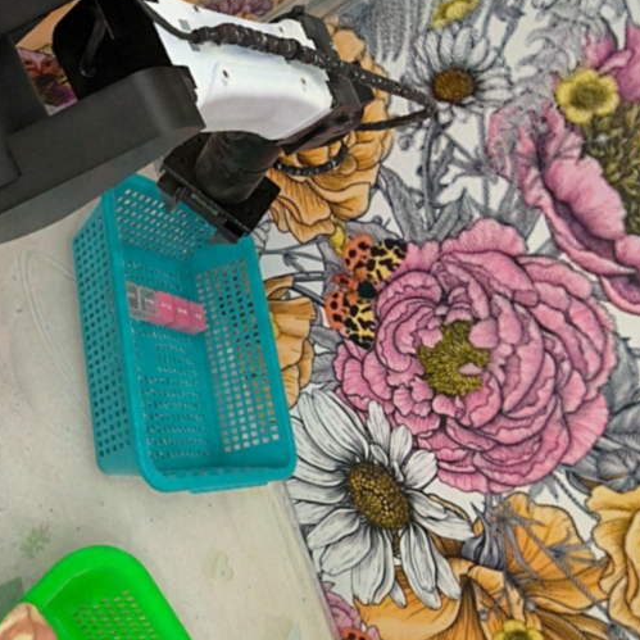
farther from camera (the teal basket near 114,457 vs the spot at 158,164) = spot at 158,164
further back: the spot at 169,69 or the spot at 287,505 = spot at 287,505
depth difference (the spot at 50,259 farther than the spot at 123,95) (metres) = 0.455
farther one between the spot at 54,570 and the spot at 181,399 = spot at 181,399
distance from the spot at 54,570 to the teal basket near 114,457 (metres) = 0.159
